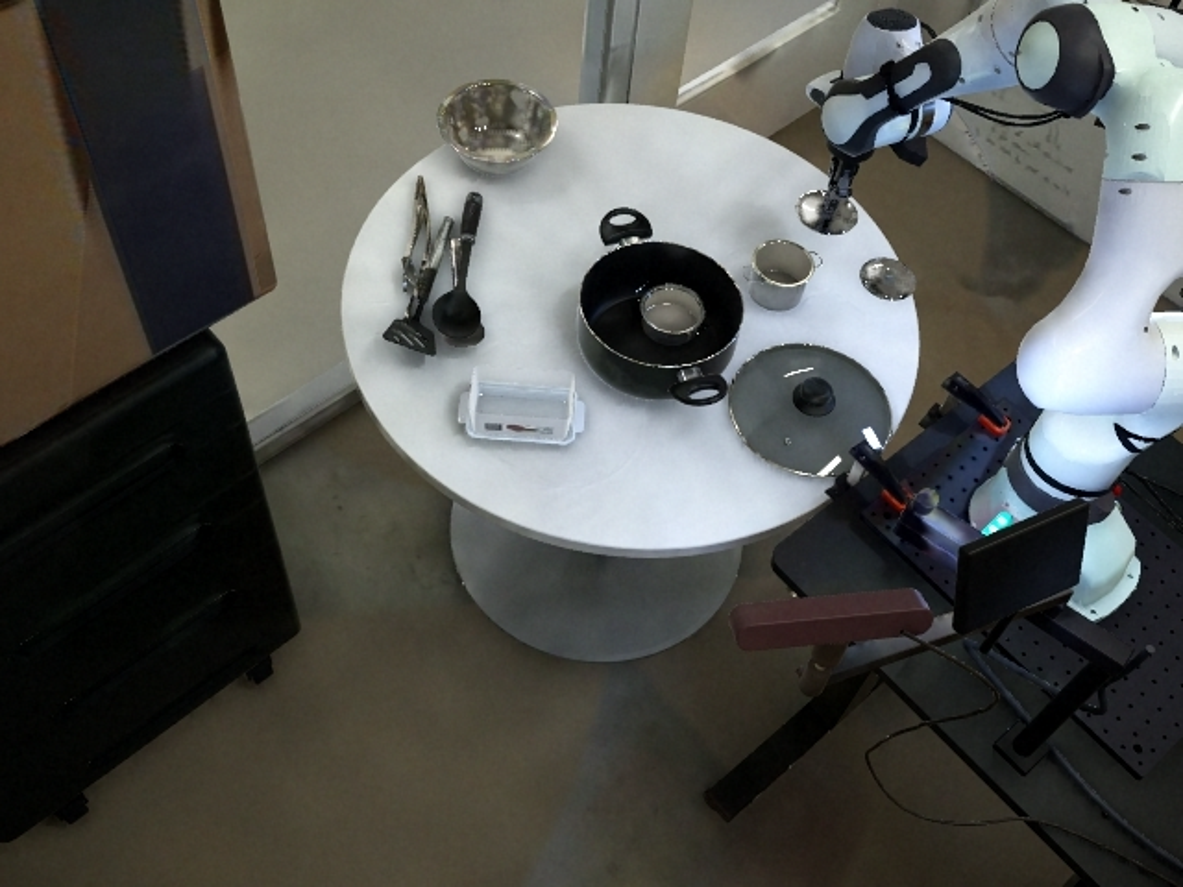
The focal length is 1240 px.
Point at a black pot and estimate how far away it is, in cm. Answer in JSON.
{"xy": [603, 346], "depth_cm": 176.8}
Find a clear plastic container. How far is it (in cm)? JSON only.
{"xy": [538, 403], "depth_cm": 181.8}
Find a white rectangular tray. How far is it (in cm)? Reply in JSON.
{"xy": [577, 422], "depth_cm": 179.1}
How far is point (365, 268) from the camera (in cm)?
195.2
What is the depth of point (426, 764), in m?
2.261
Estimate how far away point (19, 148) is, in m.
1.233
